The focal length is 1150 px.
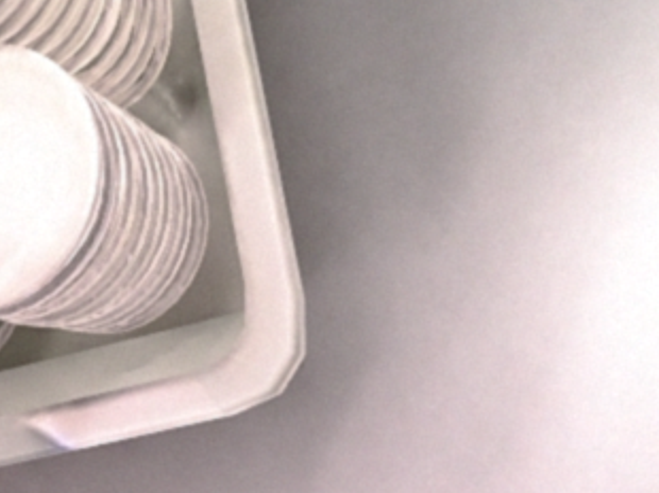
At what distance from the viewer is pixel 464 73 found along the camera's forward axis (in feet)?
1.415

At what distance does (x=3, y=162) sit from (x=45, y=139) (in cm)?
1.5

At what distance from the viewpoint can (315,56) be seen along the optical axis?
449 millimetres

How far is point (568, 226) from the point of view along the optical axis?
0.412 metres

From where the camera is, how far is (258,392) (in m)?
0.330

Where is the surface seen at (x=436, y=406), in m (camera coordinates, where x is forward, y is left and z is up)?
(0.416, -0.038, -0.058)

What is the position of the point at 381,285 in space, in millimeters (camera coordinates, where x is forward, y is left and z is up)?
(429, -19, -15)

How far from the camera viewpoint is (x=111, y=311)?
369 mm

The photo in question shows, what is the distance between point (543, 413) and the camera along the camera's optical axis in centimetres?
40.5

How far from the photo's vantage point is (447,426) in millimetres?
414

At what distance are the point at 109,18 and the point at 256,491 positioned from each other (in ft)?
0.596

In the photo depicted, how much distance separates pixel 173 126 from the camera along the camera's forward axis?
45.9 centimetres

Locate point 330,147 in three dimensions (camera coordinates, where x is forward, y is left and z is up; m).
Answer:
(0.442, 0.000, 0.038)

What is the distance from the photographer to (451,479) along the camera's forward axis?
0.411 metres
